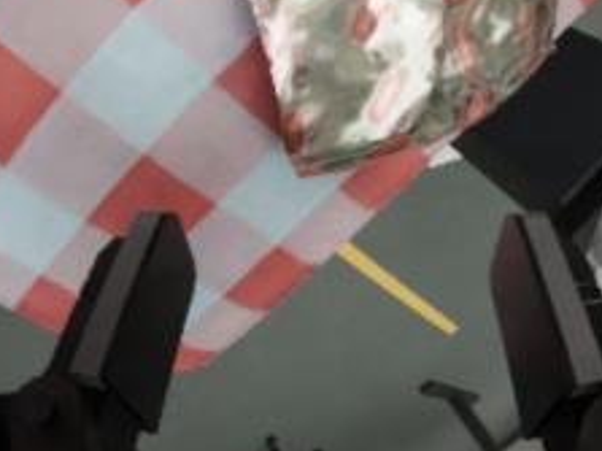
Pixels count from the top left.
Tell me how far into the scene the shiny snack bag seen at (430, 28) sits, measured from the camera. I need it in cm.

16

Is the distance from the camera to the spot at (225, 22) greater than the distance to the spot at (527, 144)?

No.

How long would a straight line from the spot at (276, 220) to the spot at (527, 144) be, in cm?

23

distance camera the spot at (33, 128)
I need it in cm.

16

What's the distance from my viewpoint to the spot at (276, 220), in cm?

22

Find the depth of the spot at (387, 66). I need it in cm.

16

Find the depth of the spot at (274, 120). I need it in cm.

19

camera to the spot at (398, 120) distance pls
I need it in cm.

18

